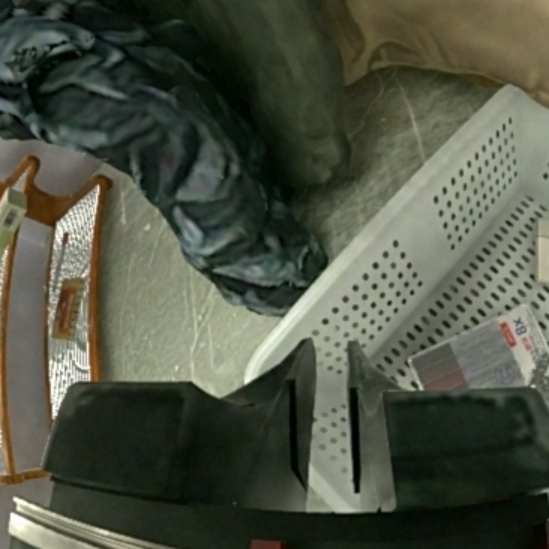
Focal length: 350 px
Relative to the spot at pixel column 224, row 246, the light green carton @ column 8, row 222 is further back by 16.4 cm.
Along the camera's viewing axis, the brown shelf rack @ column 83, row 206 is 58.0 cm out.
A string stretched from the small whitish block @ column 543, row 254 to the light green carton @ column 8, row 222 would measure 63.4 cm.
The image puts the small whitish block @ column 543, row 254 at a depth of 23.2 cm.
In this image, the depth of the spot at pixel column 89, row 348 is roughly 45.2 cm.
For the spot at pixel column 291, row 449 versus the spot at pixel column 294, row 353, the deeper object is the spot at pixel column 294, row 353.
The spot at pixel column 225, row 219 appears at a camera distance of 22.1 cm.
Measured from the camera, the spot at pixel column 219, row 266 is 24.5 cm away.
